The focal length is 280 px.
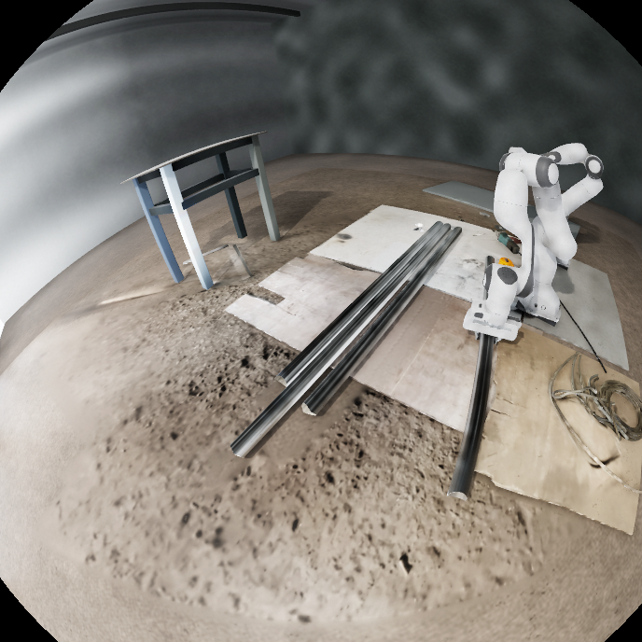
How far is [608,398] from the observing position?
0.559 meters

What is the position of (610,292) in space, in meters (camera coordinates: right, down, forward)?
(1.645, -0.194, 0.999)

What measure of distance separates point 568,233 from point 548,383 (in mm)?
539

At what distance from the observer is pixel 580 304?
38.29 inches

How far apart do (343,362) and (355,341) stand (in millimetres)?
156

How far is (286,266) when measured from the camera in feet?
4.898

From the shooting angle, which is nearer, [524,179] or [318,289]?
[524,179]

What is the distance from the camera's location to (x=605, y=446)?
19.65 inches

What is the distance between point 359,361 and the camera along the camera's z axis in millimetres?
905

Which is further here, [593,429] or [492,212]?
[492,212]

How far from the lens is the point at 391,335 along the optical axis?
1012mm

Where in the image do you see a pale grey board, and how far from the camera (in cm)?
[594, 295], 100.4 cm

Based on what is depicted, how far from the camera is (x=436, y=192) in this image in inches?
86.77

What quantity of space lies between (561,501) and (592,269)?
60.04 inches

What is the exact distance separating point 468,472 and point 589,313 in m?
1.082

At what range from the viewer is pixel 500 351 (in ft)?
2.821

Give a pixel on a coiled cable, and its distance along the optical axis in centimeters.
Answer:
(638, 402), 52.3 centimeters

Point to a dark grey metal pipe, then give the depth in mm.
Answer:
[467,456], 587 mm

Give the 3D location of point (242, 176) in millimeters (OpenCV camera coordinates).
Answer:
(-438, -798, 1388)

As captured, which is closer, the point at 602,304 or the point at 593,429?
the point at 593,429
